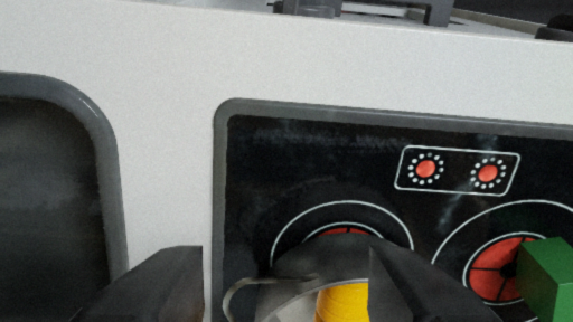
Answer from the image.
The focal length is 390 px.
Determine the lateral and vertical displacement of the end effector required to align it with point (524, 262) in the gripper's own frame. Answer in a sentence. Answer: Move the gripper 15.0cm right and 4.8cm down.
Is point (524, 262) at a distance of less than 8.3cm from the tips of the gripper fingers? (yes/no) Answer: no
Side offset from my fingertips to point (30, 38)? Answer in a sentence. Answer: I'd say 12.4cm left.
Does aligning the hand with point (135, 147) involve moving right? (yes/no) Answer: no
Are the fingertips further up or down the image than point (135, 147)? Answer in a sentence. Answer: The fingertips are further down in the image.
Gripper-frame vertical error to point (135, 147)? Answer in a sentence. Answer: The gripper should go 2.7cm up.
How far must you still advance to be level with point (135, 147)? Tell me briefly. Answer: Roughly 9.9cm.
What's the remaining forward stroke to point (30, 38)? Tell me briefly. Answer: About 8.2cm.
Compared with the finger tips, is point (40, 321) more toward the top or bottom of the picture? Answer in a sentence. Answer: Point (40, 321) is nearer the bottom of the picture than the finger tips.
